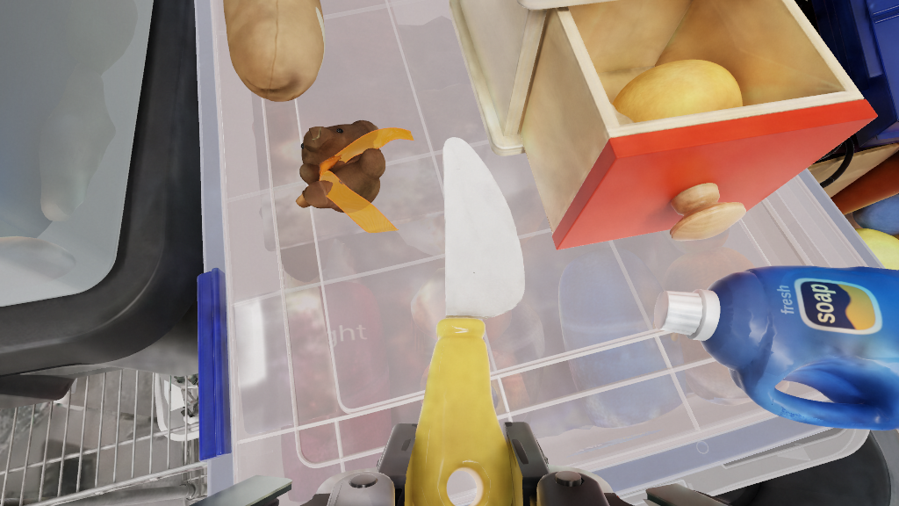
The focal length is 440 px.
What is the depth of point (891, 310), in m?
0.192
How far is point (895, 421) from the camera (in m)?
0.189
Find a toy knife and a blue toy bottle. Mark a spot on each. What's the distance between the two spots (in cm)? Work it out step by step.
Toy knife: at (452, 422), depth: about 11.3 cm
Blue toy bottle: at (823, 330), depth: about 19.3 cm
Offset in the image plane: about 16.3 cm
Depth offset = 19.3 - 11.3 = 8.0 cm
Distance = sqrt(offset in the image plane^2 + depth offset^2) = sqrt(16.3^2 + 8.0^2) = 18.2 cm
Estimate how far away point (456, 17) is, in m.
0.324
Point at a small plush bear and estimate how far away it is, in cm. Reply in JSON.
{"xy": [335, 166], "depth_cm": 25.2}
